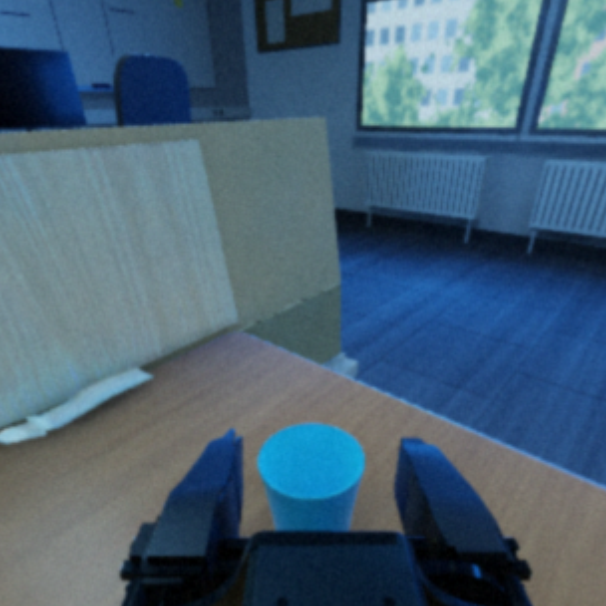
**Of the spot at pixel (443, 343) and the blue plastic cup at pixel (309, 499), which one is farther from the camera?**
the spot at pixel (443, 343)

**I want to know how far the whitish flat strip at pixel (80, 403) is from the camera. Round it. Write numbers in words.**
twenty-eight centimetres

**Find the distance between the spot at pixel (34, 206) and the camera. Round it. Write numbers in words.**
twenty-seven centimetres

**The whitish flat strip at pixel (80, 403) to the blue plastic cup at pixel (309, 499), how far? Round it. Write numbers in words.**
twenty-one centimetres

